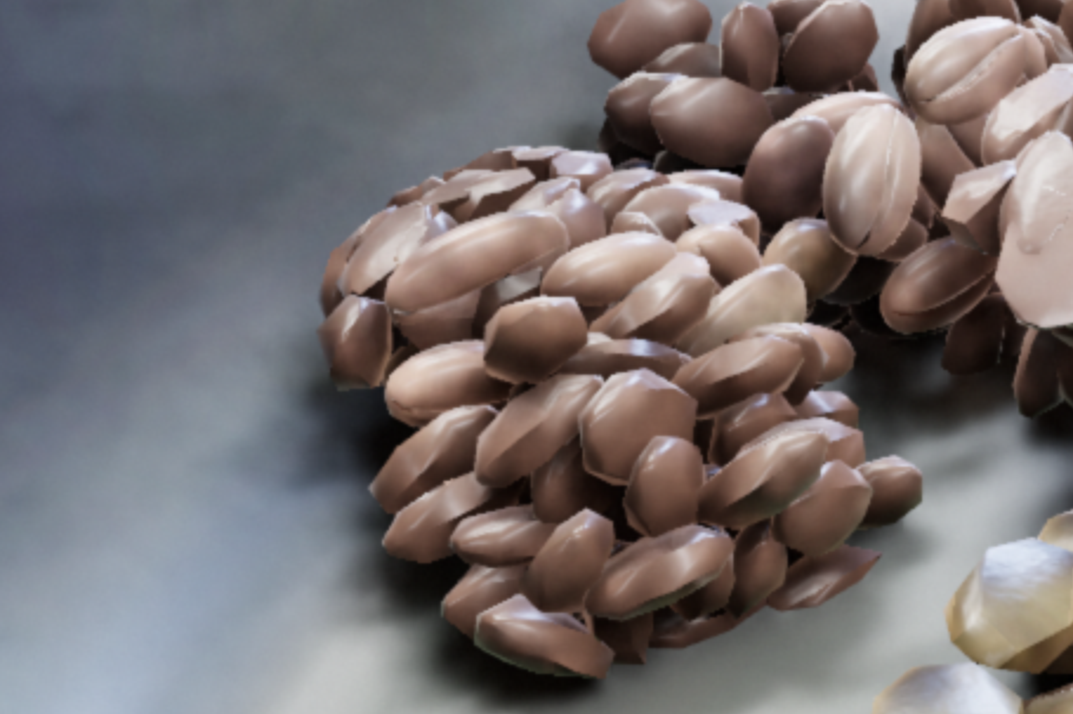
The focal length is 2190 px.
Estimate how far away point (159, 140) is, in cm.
16.1
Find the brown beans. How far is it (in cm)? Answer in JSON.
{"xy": [661, 444], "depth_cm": 13.1}
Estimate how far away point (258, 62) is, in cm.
16.9
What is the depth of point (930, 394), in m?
0.162
